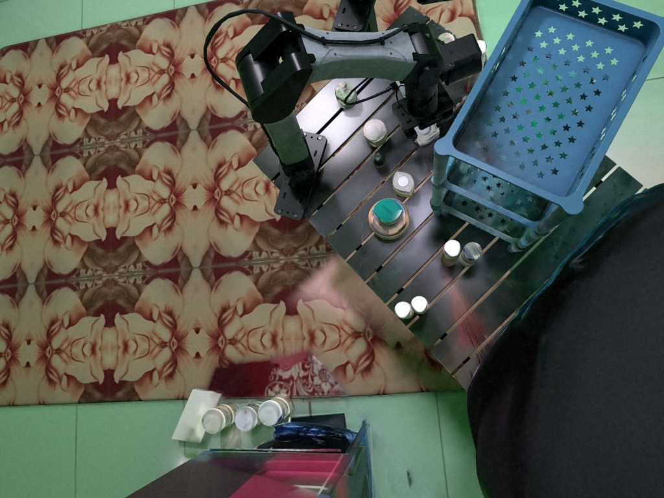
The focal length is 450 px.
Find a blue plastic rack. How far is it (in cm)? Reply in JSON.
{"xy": [585, 133], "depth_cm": 61.2}
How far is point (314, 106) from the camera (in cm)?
106.2
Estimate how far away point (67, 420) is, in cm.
164.3
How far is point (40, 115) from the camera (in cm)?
184.9
